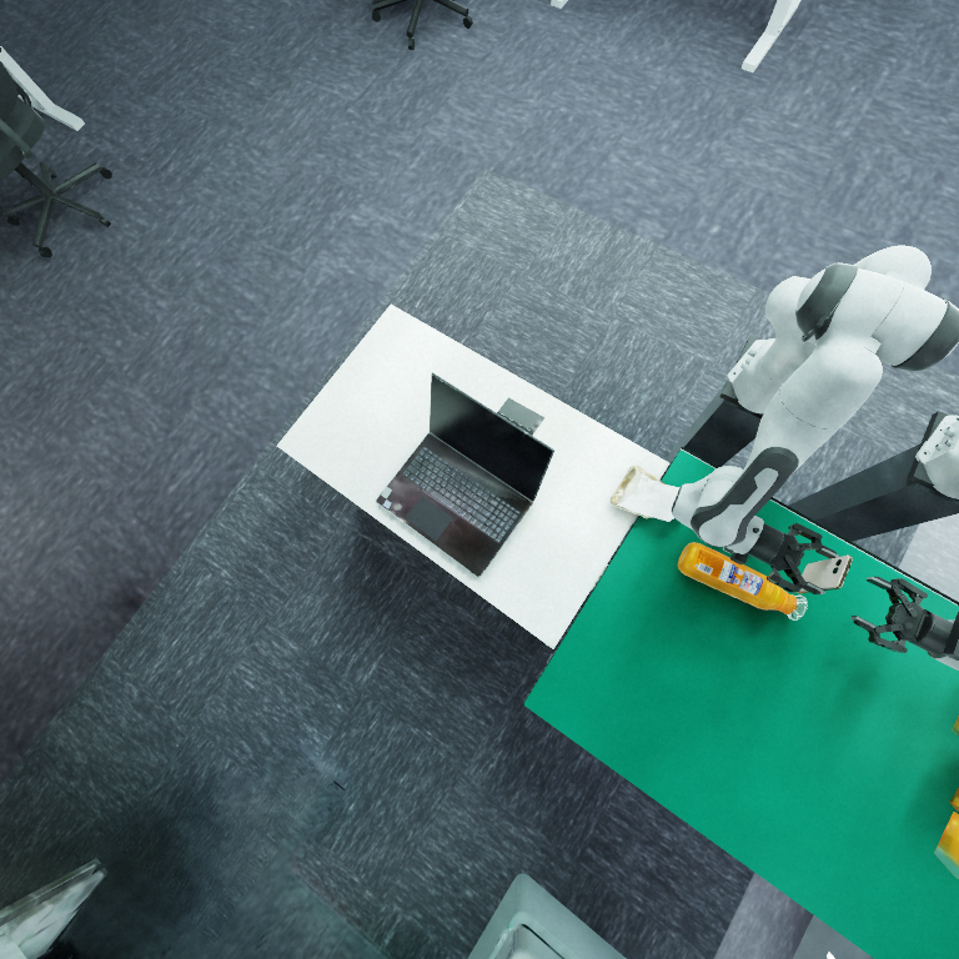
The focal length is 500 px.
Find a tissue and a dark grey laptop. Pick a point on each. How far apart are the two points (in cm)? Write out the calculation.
Tissue: at (649, 505), depth ≈ 131.0 cm
Dark grey laptop: at (465, 482), depth ≈ 140.7 cm
Offset across the image ≈ 49.1 cm
Depth offset = 140.7 - 131.0 = 9.7 cm
Total distance = √(offset across the image² + depth offset²) = √(49.1² + 9.7²) = 50.0 cm
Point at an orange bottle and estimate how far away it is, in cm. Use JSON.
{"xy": [717, 566], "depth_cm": 122.4}
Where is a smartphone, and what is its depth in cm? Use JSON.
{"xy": [821, 576], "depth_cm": 105.9}
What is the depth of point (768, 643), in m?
1.233
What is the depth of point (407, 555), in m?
2.146
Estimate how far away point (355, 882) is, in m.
1.825
